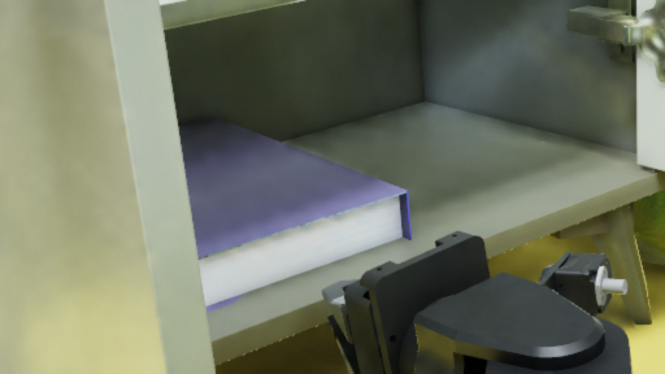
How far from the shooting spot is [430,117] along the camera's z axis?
3.229 ft

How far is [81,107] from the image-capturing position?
319 millimetres

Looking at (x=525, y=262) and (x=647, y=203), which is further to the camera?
(x=525, y=262)

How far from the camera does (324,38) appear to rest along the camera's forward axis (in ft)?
3.15

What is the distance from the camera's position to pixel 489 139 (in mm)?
903

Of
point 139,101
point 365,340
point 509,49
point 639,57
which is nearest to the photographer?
point 139,101

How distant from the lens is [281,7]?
3.047 feet

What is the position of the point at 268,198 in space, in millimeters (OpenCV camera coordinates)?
(-42, 7, 715)

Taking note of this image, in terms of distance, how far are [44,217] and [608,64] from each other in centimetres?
55.3

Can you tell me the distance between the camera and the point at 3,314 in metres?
0.49

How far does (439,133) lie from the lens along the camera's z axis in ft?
3.07

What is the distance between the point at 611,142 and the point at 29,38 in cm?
59.3

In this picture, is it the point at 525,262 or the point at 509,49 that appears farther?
the point at 525,262

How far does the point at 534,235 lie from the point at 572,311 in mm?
276

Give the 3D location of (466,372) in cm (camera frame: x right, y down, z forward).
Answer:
(5.7, 7.9, 46.8)

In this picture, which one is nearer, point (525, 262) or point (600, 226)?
point (600, 226)

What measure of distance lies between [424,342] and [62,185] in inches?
7.61

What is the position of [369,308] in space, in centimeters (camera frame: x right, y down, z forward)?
(1.7, 5.6, 50.4)

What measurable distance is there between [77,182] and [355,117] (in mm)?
666

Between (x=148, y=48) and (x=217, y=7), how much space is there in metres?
0.62

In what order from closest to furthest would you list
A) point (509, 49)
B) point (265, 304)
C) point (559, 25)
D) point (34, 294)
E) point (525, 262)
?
point (34, 294) → point (265, 304) → point (559, 25) → point (509, 49) → point (525, 262)

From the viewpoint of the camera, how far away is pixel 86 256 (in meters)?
0.35

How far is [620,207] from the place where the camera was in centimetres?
79.6
